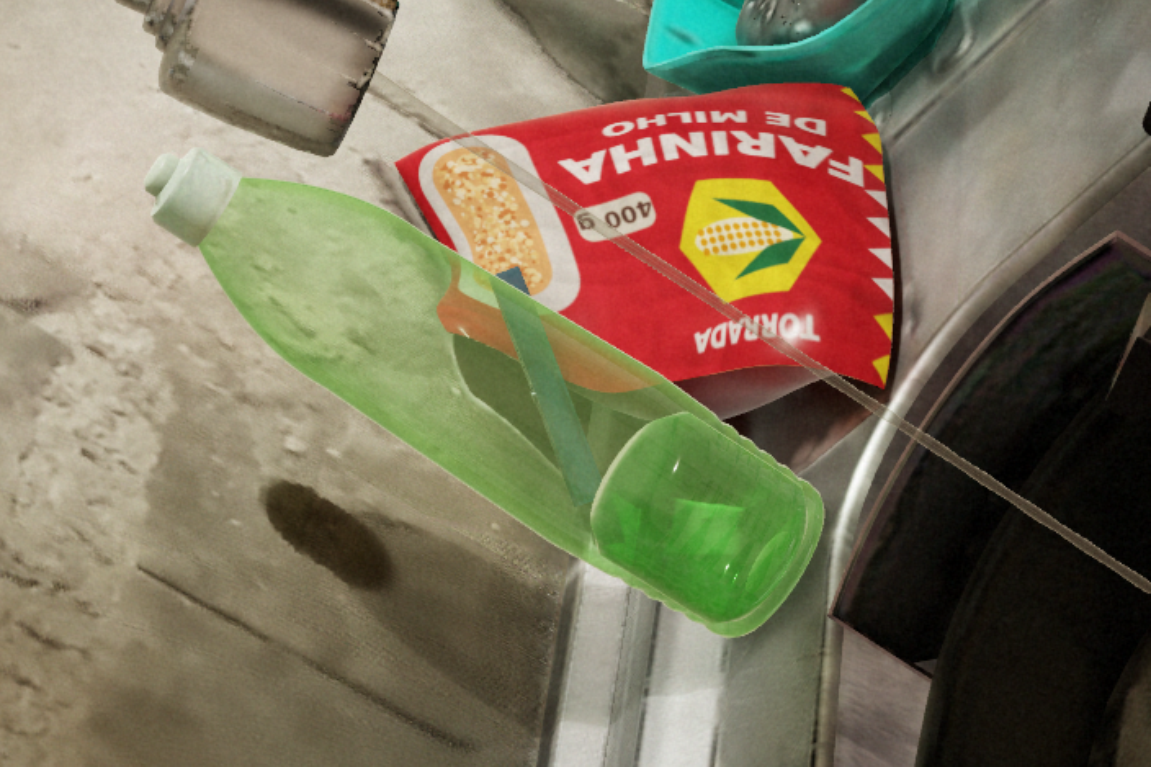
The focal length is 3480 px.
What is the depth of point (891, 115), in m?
1.284
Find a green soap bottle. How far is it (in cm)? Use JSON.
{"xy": [342, 324], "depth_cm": 109.2}
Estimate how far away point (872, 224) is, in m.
1.204
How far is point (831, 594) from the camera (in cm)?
110.9
